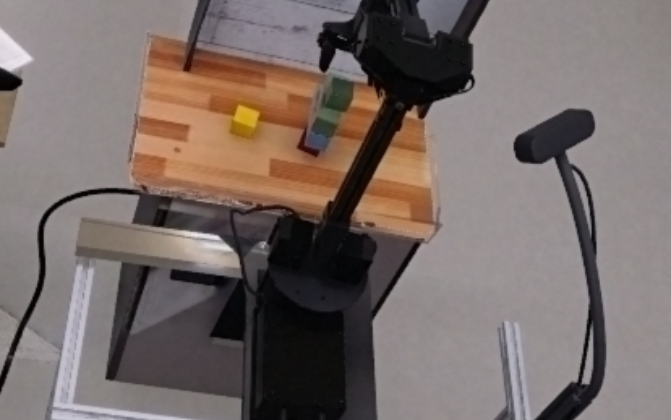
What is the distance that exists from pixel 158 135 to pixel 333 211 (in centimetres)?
37.9

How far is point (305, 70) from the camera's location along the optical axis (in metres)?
1.559

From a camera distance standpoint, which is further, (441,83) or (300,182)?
(300,182)

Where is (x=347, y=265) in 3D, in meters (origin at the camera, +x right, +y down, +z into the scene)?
(0.013, 0.058, 1.174)

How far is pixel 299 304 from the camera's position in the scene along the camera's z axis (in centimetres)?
116.7

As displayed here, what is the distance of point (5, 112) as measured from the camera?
201.4 centimetres

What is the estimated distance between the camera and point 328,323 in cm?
120.8

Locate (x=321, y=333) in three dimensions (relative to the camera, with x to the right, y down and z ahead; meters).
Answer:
(-0.015, 0.131, 1.195)

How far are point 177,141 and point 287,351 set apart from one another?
371 millimetres

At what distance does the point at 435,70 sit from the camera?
972 millimetres

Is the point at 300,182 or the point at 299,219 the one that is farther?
the point at 300,182

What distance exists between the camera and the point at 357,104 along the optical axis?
5.087 feet

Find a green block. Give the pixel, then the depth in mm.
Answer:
[326,124], 1397 mm

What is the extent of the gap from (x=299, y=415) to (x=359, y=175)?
0.265 m

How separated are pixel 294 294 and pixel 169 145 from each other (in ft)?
1.103

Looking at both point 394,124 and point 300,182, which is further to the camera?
point 300,182

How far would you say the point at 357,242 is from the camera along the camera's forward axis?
1.176 metres

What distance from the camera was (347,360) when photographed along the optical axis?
4.089ft
